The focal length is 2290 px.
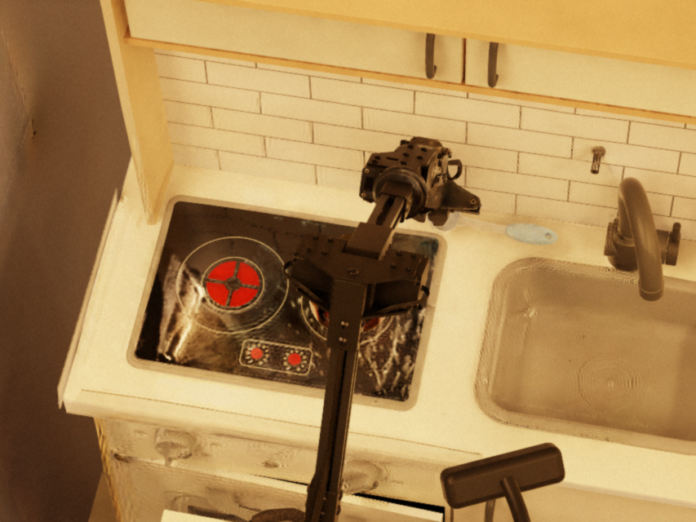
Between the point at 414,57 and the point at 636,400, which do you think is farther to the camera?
the point at 636,400

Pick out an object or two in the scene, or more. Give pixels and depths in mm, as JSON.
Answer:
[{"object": "tap lever", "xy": [670, 252], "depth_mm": 2169}, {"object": "stove knob", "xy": [170, 448], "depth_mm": 2173}, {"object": "kitchen utensil", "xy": [531, 236], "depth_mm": 2188}]

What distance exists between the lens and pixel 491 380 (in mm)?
2187

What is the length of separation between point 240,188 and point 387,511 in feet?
1.150

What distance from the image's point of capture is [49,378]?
8.558 feet

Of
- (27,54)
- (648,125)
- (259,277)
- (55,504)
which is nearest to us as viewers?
(648,125)

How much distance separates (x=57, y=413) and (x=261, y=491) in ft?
1.584

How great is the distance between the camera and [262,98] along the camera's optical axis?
215.7cm

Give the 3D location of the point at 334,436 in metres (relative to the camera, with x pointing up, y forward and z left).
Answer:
(-0.139, 1.817, 0.010)

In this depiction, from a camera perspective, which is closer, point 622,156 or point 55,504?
point 622,156

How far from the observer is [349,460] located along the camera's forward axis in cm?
215.7

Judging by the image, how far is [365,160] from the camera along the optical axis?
2.214m

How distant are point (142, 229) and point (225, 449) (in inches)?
9.21

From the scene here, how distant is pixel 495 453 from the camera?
2110 millimetres

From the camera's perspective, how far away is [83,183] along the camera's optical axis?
2652mm

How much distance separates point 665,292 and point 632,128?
19.6cm

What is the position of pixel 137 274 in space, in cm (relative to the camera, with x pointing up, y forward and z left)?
(-1.3, 222.2, 20.4)

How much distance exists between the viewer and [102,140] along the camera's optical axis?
2.704 metres
